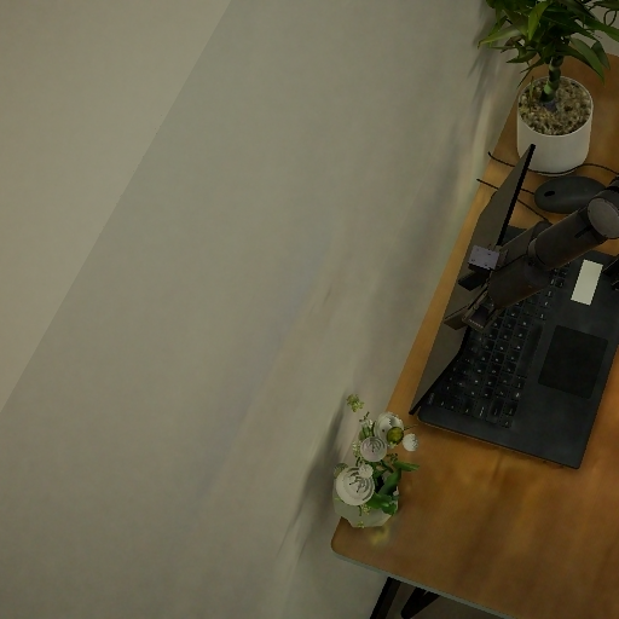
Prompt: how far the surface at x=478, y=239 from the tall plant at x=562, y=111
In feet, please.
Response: around 0.8 ft

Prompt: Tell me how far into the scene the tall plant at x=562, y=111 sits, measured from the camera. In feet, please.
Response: around 9.9 ft

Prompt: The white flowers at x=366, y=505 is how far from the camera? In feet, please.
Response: around 9.0 ft

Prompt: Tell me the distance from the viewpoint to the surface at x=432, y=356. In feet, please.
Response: around 9.5 ft

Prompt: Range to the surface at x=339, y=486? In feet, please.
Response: around 8.8 ft

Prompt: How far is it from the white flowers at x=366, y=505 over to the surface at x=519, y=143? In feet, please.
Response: around 2.1 ft

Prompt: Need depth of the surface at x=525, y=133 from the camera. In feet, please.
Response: around 9.9 ft

